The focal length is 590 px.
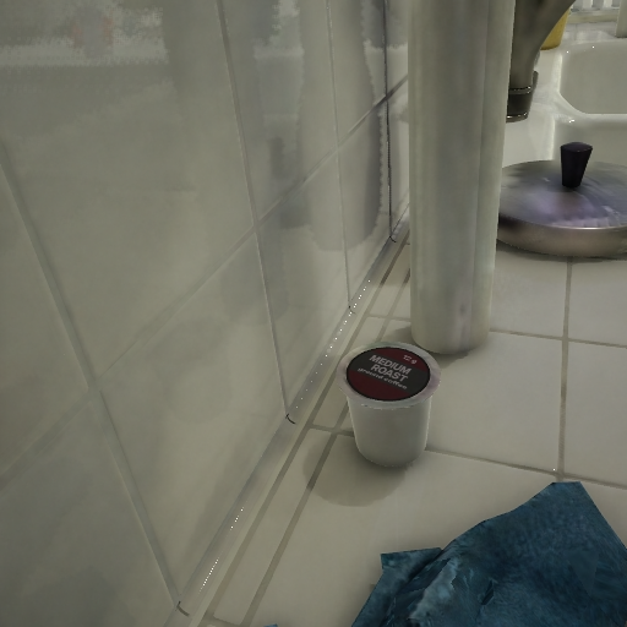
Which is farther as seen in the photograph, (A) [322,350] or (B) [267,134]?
(A) [322,350]

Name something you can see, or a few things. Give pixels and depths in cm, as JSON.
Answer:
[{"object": "tall hollow tube", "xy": [452, 278], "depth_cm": 32.8}, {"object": "coffee pod", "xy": [396, 412], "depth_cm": 26.4}]

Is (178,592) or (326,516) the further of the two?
(326,516)

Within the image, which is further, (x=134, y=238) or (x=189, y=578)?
(x=189, y=578)

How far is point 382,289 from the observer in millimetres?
430

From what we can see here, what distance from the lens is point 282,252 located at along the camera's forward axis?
287 millimetres

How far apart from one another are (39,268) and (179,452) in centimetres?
9.8

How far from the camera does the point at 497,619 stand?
19.1 centimetres

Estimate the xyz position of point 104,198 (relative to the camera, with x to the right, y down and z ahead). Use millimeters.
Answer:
(-59, -33, 167)

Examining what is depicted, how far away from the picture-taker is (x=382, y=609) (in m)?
0.214

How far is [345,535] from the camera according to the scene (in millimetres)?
258

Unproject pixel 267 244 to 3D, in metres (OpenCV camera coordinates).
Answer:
(-0.021, -0.032, 0.270)

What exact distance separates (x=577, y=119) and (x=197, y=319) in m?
0.756

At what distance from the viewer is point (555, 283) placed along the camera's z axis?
0.414 m

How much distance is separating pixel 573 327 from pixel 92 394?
0.990 ft

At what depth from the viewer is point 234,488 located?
0.879ft

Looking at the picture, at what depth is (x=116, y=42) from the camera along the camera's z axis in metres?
0.164

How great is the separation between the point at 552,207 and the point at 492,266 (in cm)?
15.3
